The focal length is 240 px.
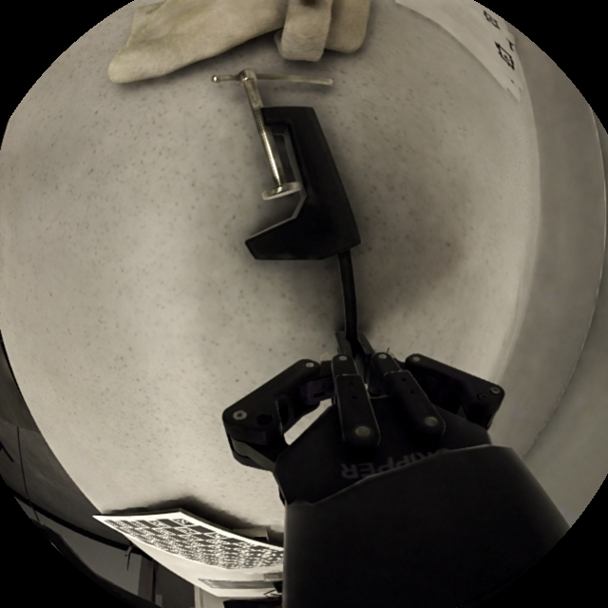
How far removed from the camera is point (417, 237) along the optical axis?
0.16 m

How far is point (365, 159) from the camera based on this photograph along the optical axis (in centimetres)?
13.8

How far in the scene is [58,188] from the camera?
9.3 cm

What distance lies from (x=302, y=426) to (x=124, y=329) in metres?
0.16

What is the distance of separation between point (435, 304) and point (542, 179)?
269 millimetres

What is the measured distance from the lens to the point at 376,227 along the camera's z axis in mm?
154

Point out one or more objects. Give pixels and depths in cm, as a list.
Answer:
- black clamp [319,237]: 12.4 cm
- checkerboard calibration board [178,529]: 19.2 cm

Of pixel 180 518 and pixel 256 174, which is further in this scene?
pixel 180 518

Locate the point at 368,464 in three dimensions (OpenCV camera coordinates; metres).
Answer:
(0.020, 0.050, 0.062)

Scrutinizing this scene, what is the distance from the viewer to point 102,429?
0.15 metres

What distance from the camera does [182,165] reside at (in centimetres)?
11.6

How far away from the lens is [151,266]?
5.11 inches

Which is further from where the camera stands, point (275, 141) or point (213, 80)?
point (275, 141)

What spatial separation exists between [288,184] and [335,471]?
0.399ft

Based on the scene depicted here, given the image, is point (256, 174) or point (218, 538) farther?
point (218, 538)

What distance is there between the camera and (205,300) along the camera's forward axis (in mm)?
144

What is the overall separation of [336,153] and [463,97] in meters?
0.17

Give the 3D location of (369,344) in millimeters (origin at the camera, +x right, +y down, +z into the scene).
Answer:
(40, 25, 144)
